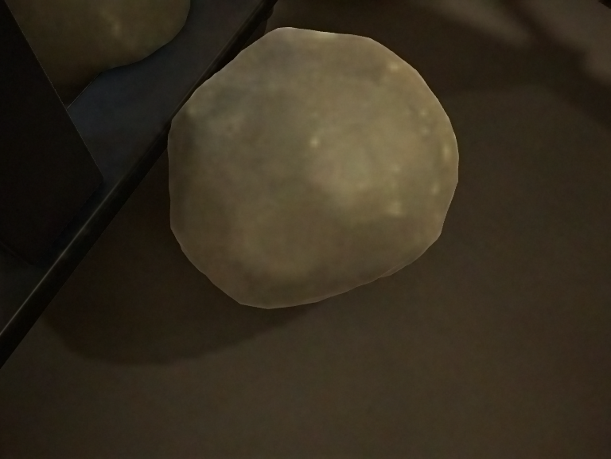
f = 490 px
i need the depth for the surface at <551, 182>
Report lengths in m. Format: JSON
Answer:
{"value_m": 0.528}
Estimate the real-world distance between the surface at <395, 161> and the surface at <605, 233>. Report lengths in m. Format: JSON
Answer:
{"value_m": 0.338}
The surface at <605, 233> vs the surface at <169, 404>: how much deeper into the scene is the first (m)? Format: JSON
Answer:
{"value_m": 0.106}
